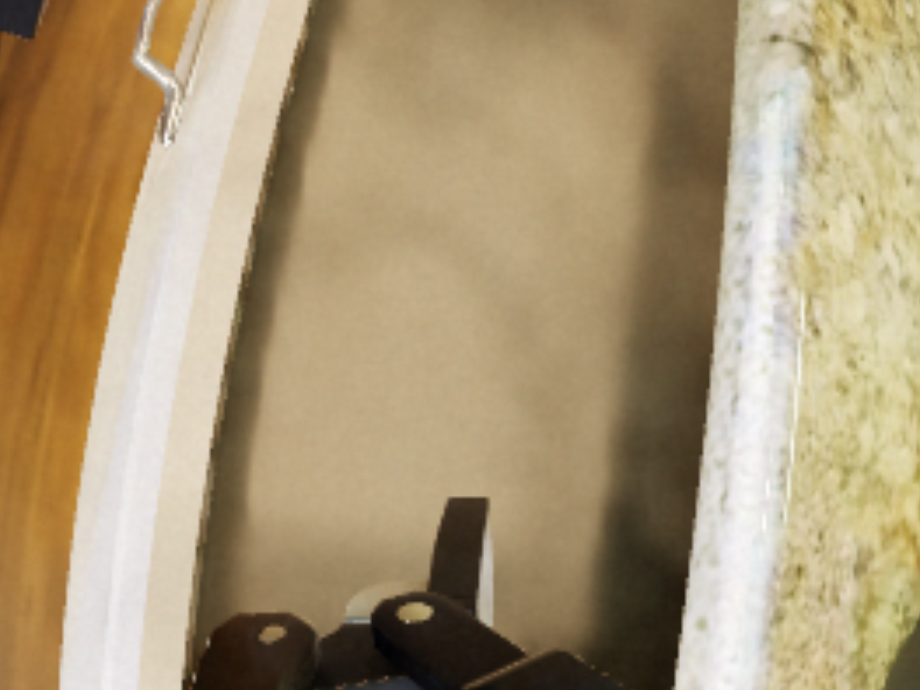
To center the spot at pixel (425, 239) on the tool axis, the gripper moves nine centimetres to the left and two centimetres up.
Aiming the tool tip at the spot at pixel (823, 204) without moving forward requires seven centimetres to the right and five centimetres up.
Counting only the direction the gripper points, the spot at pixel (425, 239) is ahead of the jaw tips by twenty-five centimetres.
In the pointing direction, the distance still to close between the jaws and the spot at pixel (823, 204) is sixteen centimetres.
